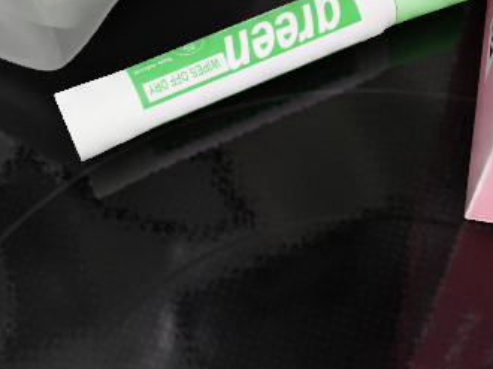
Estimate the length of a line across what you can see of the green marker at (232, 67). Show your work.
Actual size ≈ 1.6 cm
Edges: (217, 33), (242, 90)
Apparent size = √((242 - 217)² + (90 - 33)²) = 62 px
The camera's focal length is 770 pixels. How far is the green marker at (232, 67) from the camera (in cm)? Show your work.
Distance from the camera = focal length × actual size / apparent size = 770 × 1.6 / 62 = 19.9 cm
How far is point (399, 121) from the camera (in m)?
0.202
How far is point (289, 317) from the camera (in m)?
0.176
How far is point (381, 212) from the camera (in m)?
0.188
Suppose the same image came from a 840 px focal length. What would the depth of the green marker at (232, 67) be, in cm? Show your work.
Distance from the camera = focal length × actual size / apparent size = 840 × 1.6 / 62 = 21.7 cm
